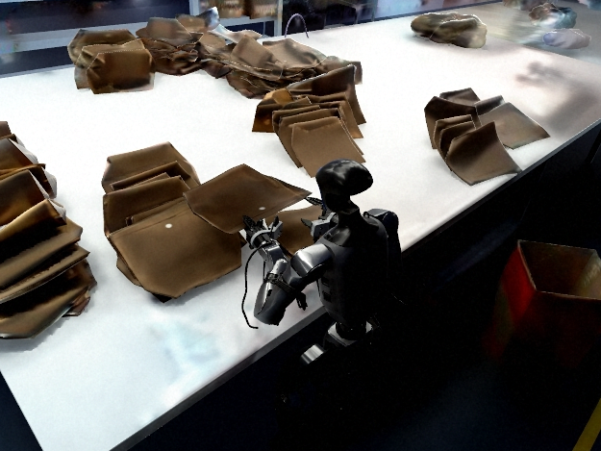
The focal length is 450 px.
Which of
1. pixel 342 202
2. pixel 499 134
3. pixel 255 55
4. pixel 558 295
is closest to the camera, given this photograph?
pixel 342 202

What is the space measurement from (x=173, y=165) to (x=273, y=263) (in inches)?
27.92

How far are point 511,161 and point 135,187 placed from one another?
1842mm

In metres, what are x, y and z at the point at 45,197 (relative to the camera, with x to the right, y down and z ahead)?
(-0.858, -0.094, 1.513)

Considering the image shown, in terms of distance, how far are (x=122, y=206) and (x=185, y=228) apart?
22.1 centimetres

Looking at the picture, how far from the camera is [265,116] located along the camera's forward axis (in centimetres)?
240.1

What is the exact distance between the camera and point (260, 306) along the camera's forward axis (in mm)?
1197

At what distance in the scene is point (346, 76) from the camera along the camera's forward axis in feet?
8.120

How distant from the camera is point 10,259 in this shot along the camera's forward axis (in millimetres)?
1319

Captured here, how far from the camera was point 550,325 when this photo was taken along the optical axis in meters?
2.088

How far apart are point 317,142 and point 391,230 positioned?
1.021 metres

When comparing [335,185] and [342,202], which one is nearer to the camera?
[335,185]

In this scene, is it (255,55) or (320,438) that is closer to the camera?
(320,438)

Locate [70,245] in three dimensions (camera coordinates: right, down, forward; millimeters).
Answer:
(-700, 62, 1370)

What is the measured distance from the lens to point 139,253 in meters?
1.416

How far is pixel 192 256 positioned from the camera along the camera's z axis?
1478 mm

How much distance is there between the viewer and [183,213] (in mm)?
1571
